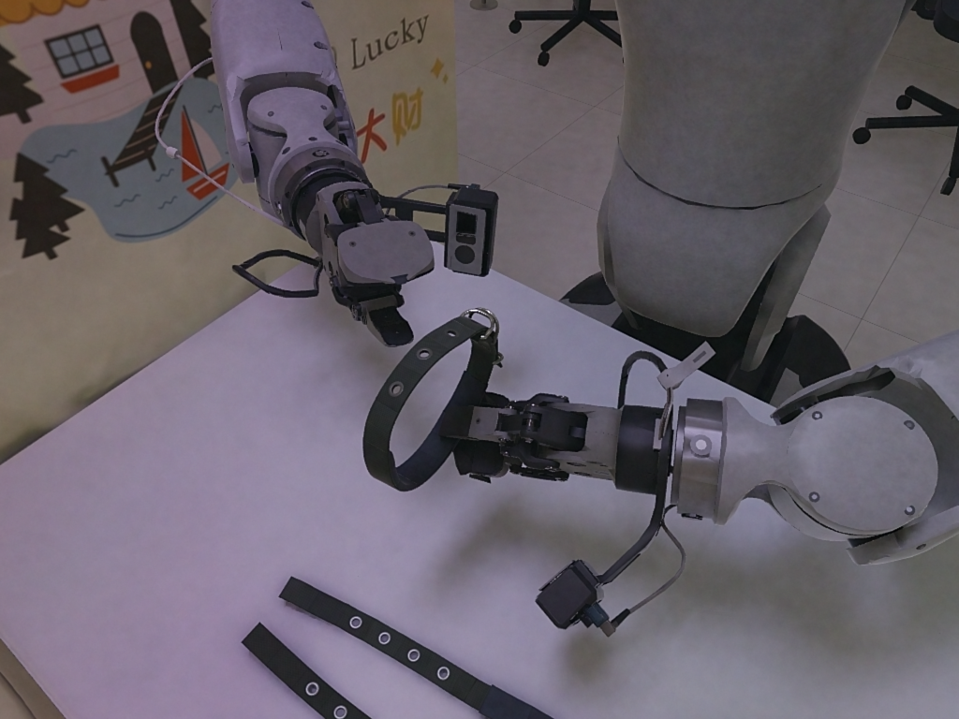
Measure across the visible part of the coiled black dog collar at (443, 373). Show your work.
True size ≈ 12.8 cm
Edge pixels: (381, 481), (482, 308)
Size in the image = √((482 - 381)² + (481 - 308)²) = 200 px
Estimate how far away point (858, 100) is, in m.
0.589
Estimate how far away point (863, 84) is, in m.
0.568
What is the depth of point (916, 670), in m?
0.521
